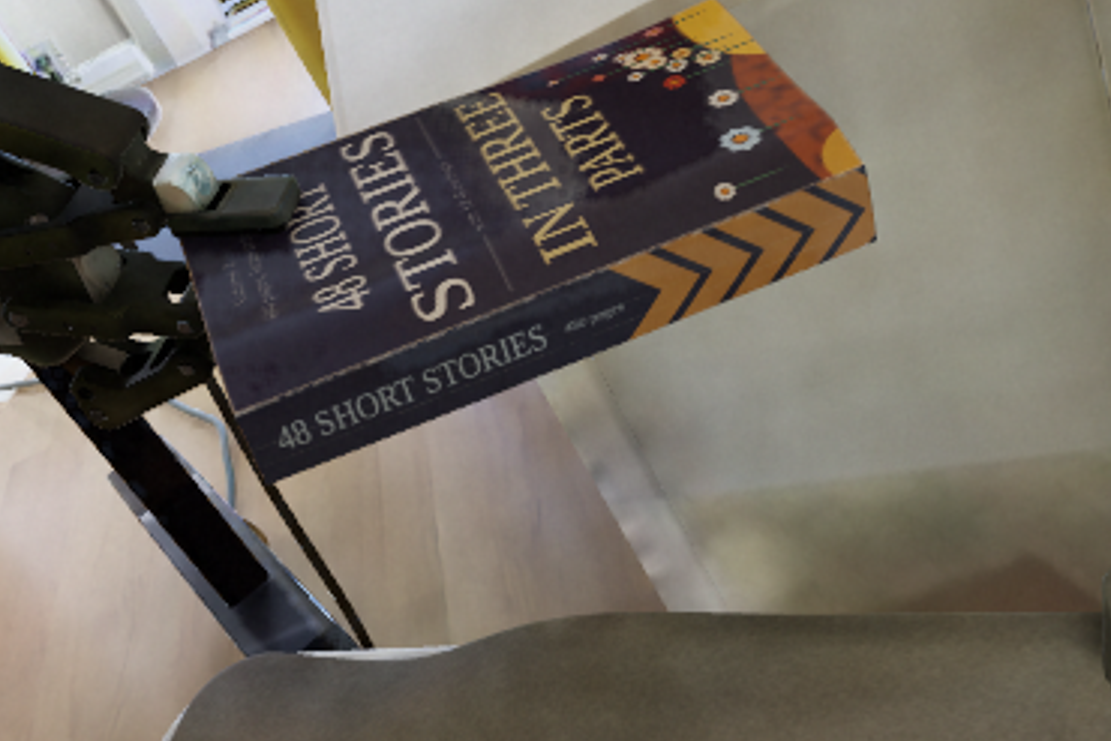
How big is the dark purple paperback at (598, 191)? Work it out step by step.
Actual size ≈ 18.8 cm
Endpoints: (210, 347), (816, 105)
Size in the image = √((816 - 210)² + (347 - 105)²) = 653 px
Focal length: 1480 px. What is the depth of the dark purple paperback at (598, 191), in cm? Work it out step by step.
Depth = focal length × actual size / size in the image = 1480 × 18.8 / 653 = 42.6 cm
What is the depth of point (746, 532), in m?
0.71
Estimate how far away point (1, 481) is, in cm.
188.2
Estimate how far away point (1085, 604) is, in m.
0.79
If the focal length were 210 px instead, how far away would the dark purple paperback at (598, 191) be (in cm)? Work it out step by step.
Depth = focal length × actual size / size in the image = 210 × 18.8 / 653 = 6.0 cm
